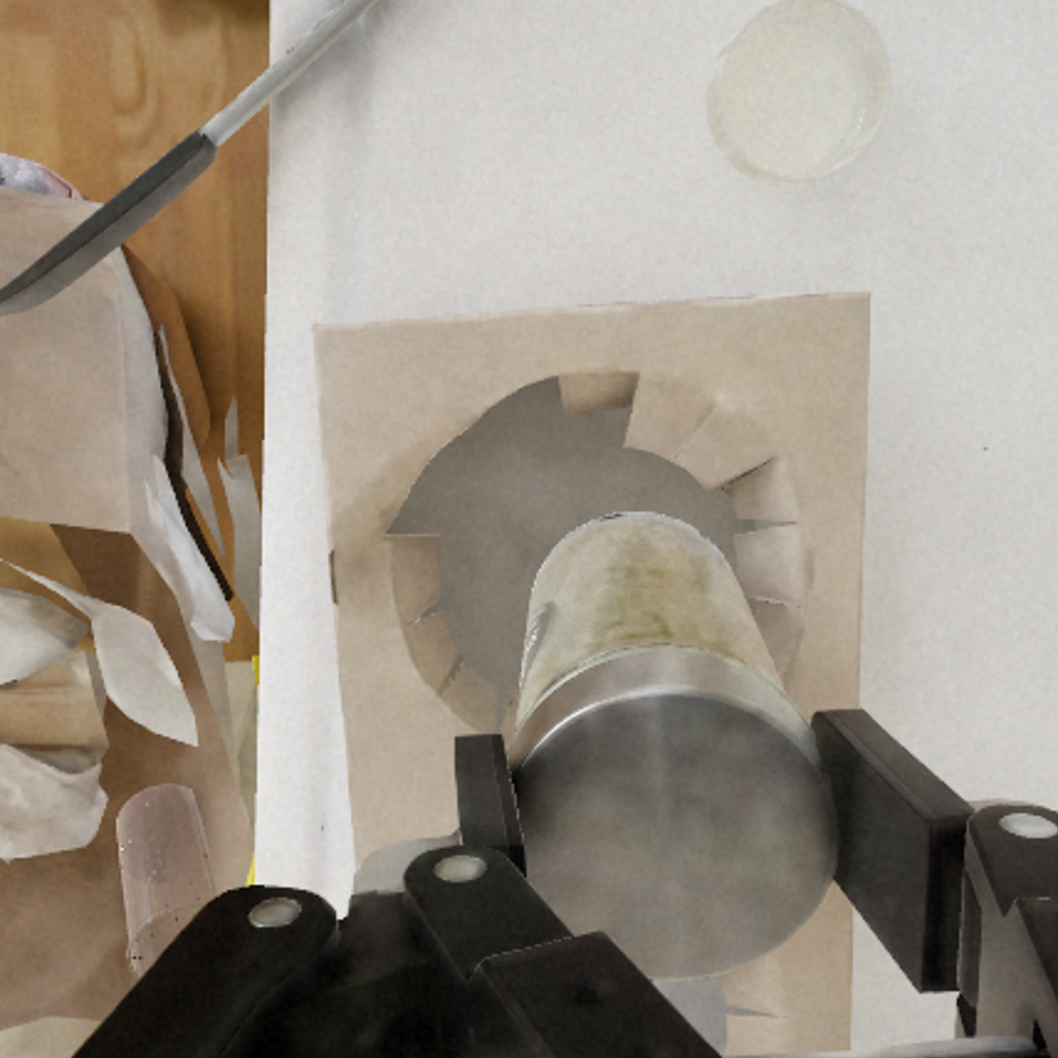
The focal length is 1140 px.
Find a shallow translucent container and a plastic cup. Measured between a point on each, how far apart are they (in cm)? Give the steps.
Shallow translucent container: pixel (770, 85), depth ≈ 28.0 cm
Plastic cup: pixel (149, 844), depth ≈ 52.7 cm
Gap in the image plane ≈ 32.7 cm
Depth gap = 52.7 − 28.0 = 24.7 cm
Total distance = √(gap in the image plane² + depth gap²) = √(32.7² + 24.7²) = 41.0 cm
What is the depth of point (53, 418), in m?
0.444
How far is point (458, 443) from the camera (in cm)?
29.6
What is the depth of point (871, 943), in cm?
33.6
